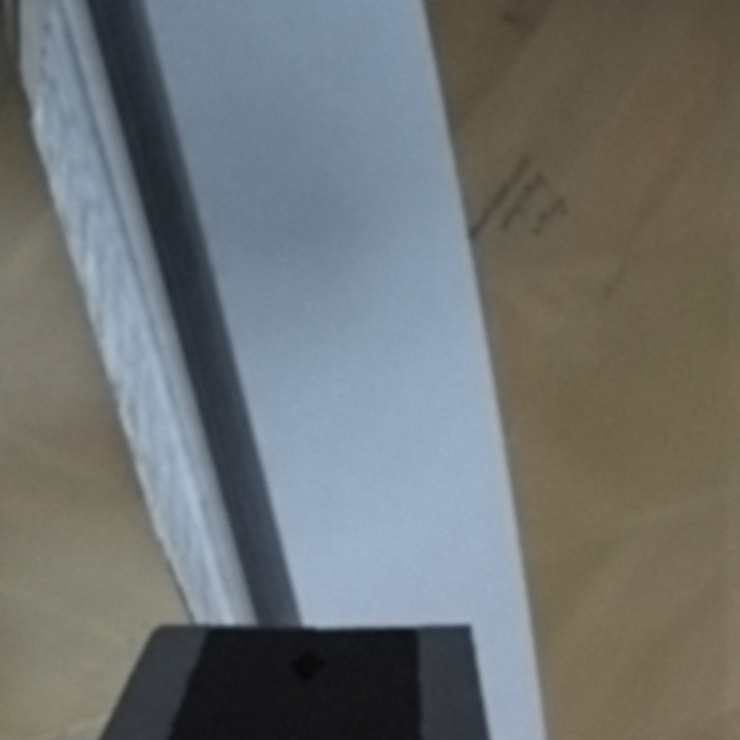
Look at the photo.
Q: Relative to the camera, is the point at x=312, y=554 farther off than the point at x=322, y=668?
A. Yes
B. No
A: A
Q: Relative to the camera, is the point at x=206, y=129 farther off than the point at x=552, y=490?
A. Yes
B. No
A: B
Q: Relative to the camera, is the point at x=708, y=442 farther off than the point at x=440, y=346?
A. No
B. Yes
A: B
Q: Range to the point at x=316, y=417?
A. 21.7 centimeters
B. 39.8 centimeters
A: A
